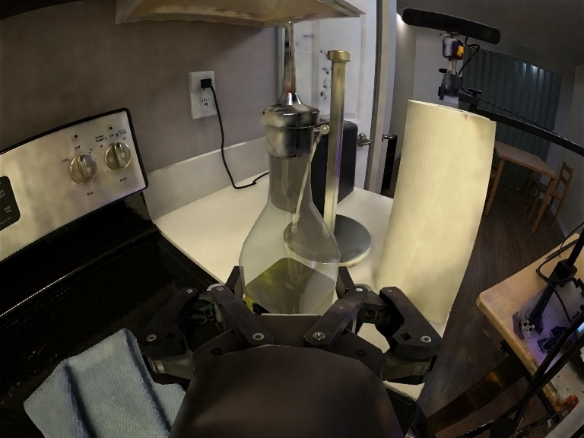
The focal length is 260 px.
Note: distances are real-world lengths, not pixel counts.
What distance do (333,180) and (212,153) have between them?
0.372 m

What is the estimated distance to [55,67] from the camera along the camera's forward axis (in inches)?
10.81

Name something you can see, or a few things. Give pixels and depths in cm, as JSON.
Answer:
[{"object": "bottle pourer", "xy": [291, 126], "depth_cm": 11.6}, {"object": "door", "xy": [382, 17], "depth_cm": 86.7}, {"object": "paper towel roll", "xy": [452, 163], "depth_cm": 23.0}]

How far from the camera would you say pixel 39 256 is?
310mm

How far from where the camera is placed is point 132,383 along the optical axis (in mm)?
215

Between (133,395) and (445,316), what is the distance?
0.416 meters

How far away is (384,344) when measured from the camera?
0.293 m

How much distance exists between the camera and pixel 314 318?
0.404 feet

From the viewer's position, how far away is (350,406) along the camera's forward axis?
0.048m

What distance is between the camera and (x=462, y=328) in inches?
48.26

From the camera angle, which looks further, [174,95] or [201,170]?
[201,170]

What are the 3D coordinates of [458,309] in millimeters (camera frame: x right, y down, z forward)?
(1087, 595, 1358)

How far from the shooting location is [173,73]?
0.494m

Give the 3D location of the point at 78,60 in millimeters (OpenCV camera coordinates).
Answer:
(-421, -313, 309)

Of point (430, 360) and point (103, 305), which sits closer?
point (430, 360)

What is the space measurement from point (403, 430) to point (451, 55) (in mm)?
520

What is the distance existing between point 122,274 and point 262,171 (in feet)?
1.774

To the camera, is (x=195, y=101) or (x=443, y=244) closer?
(x=443, y=244)
